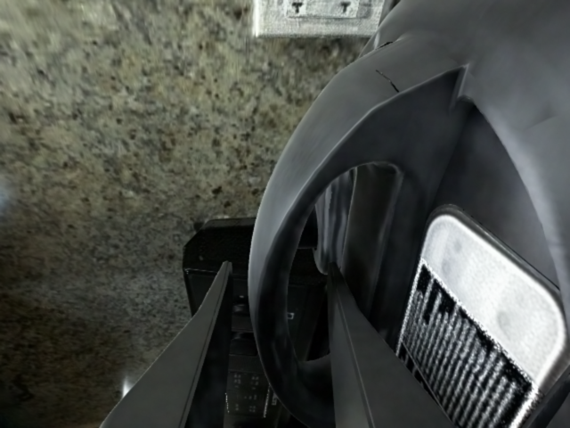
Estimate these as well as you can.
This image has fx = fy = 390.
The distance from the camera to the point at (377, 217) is 12.3 cm.
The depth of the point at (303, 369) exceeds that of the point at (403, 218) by 6.4 cm.
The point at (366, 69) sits 11.2 cm from the camera.
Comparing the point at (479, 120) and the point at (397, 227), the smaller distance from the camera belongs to the point at (479, 120).
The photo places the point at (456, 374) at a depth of 10.8 cm.
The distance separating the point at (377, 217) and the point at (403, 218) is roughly 0.9 cm.
